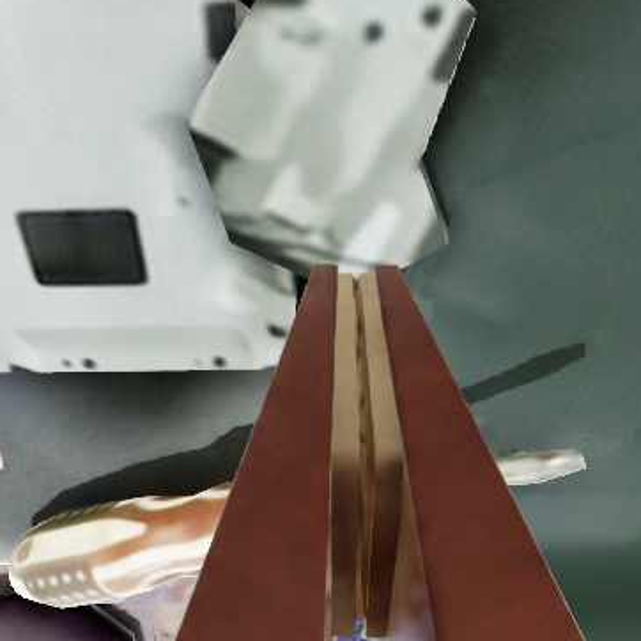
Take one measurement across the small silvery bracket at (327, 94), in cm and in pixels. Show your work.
Real span ≈ 4.9 cm
Edge pixels: (209, 80), (440, 108)
Apparent span = √((440 - 209)² + (108 - 80)²) = 233 px
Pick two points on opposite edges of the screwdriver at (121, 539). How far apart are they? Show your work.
Real span ≈ 3.2 cm
Edge pixels: (115, 501), (131, 594)
Apparent span = √((131 - 115)² + (594 - 501)²) = 94 px
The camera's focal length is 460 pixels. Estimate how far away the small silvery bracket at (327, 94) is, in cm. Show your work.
Distance from the camera = focal length × real span / apparent span = 460 × 4.9 / 233 = 9.7 cm
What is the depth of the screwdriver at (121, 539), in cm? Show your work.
Distance from the camera = focal length × real span / apparent span = 460 × 3.2 / 94 = 15.7 cm
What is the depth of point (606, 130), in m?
0.108
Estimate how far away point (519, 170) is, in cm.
11.3
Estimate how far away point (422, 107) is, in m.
0.100
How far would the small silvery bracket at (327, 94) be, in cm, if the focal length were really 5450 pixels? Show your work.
Distance from the camera = focal length × real span / apparent span = 5450 × 4.9 / 233 = 114.6 cm
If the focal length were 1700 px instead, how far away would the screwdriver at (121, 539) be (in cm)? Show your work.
Distance from the camera = focal length × real span / apparent span = 1700 × 3.2 / 94 = 57.9 cm
